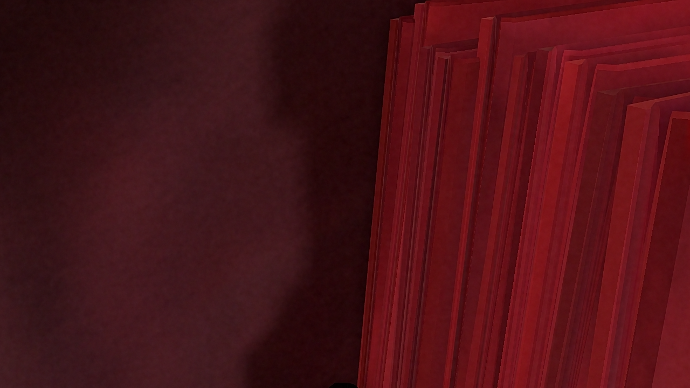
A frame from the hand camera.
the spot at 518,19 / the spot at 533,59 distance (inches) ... 0.2
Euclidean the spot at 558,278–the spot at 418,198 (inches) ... 1.1
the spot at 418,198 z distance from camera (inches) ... 3.4
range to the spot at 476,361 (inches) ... 3.2
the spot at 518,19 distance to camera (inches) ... 2.7
